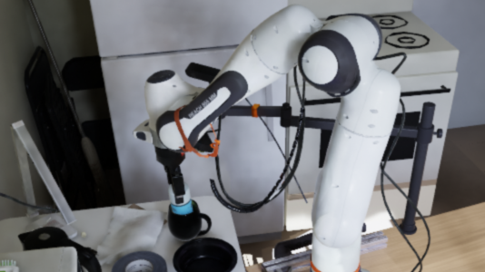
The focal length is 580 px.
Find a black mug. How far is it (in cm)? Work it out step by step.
Pixel: (188, 229)
Edges: (168, 224), (208, 216)
Size in pixels = √((208 − 168)² + (224 − 216)²) = 41 px
Actual size ≈ 12.7 cm
Distance = focal length × actual size ÷ size in pixels = 580 × 12.7 ÷ 41 = 179.7 cm
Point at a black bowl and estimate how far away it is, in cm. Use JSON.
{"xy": [197, 267], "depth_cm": 168.7}
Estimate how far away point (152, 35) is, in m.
2.237
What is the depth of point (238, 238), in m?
2.923
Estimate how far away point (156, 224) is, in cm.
184.4
